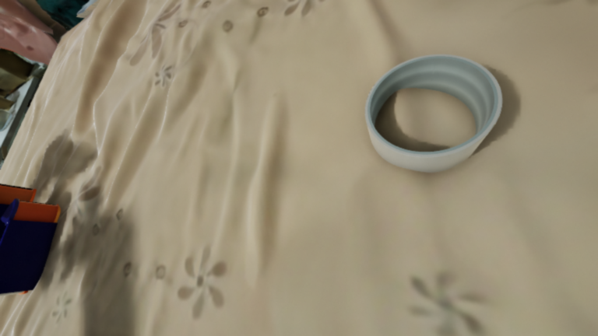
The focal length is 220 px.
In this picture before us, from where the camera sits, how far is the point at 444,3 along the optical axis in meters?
0.211

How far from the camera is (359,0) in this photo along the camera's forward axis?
24.8cm

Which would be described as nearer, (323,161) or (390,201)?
(390,201)

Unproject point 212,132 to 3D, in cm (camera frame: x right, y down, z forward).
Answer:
(-12.1, -5.0, 30.3)

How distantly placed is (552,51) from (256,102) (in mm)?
276

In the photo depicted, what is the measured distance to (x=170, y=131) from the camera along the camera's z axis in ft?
1.143

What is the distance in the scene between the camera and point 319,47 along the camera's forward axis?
265 millimetres

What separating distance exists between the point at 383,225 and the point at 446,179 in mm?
59

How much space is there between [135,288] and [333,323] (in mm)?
257

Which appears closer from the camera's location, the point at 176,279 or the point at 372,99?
the point at 372,99

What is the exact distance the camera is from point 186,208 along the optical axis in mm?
281

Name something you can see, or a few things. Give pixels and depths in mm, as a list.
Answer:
- white tape roll (460, 78): 166 mm

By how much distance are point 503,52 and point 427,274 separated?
0.192 meters

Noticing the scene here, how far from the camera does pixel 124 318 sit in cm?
26.3

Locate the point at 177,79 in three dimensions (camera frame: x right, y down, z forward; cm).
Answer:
(-19.9, -14.4, 35.2)

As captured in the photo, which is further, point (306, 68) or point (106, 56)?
point (106, 56)

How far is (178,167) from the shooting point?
31.2 cm

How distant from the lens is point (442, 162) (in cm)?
15.2
